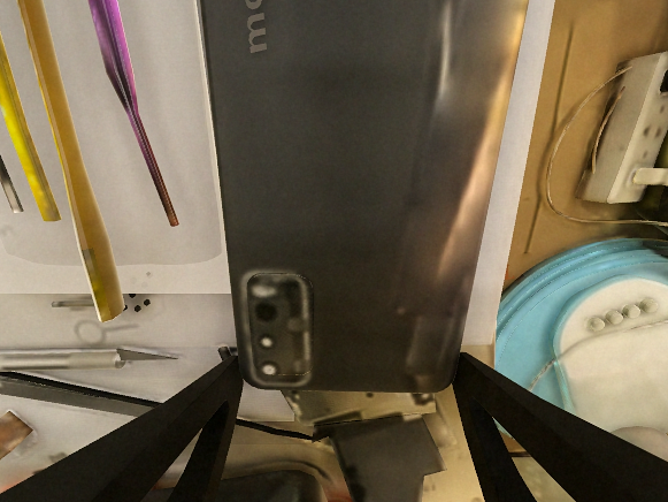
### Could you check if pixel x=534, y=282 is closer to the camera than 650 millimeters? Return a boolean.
True

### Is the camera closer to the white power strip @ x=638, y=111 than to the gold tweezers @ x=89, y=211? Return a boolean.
False

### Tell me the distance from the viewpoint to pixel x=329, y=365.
About 104 millimeters.

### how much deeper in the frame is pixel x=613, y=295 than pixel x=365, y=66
About 225 millimeters.

